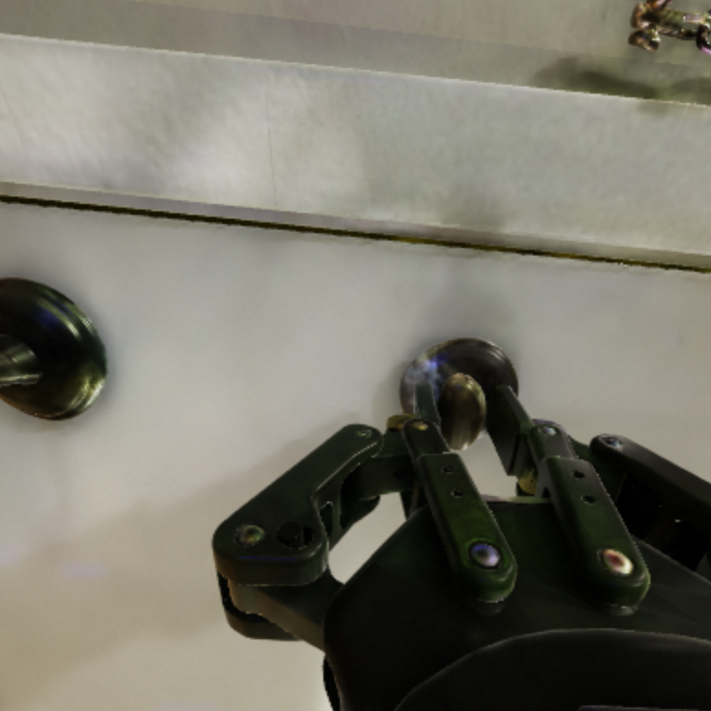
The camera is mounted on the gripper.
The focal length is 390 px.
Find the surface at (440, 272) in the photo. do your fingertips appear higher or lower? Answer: Lower.
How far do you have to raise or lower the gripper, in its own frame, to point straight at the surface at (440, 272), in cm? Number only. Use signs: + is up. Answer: 5.3
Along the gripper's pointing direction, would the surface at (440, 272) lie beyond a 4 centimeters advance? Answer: No.
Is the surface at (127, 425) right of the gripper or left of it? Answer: left
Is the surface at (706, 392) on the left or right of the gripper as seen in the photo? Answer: right
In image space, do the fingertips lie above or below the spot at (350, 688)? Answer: Above.
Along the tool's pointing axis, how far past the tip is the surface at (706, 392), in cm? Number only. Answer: 1.4
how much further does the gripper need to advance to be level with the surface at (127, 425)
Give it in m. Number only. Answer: 0.019
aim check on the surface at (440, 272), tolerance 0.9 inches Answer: No.
